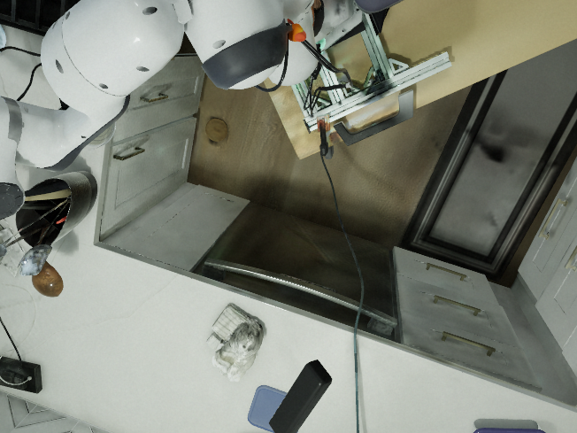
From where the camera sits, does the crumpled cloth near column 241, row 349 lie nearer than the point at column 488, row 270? Yes.
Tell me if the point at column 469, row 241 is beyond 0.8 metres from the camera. Yes.
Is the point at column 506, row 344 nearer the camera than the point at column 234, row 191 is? Yes.
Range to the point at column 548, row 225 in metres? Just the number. 1.85
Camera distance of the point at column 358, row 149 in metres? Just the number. 2.06
